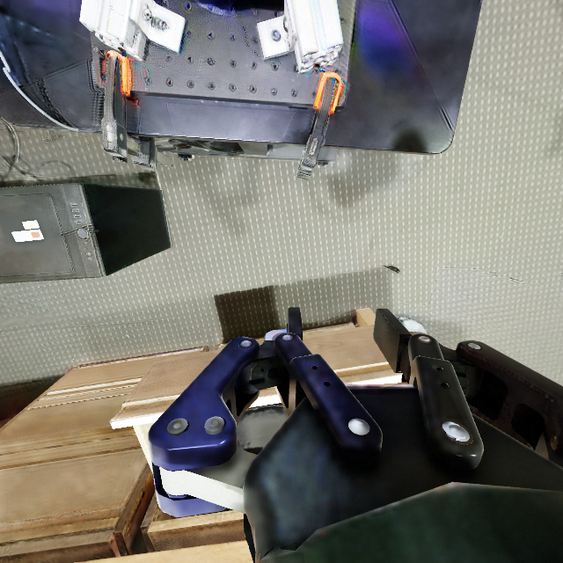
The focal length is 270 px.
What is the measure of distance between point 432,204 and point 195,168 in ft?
3.22

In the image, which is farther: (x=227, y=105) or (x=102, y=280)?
(x=102, y=280)

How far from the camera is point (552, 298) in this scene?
1.26 metres

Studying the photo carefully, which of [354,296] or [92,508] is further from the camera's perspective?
[354,296]

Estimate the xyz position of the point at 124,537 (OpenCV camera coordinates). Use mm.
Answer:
(-332, 543, 565)

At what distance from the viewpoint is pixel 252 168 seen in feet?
3.47

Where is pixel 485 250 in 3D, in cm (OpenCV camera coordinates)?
(90.2, -13.8, 118.2)

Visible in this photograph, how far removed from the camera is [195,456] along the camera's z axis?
71 millimetres

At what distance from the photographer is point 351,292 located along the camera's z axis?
1.22 metres

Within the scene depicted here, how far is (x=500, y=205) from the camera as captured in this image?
3.700 feet

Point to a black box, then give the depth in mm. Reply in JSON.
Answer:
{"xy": [91, 222], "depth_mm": 661}

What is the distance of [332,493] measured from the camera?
0.06 meters

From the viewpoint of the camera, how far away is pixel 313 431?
0.251 ft

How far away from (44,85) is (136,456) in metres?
0.84

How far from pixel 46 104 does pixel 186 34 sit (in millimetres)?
201

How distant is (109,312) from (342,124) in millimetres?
1267

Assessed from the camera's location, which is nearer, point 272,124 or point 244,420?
point 272,124

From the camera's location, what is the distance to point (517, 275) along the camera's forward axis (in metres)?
1.22
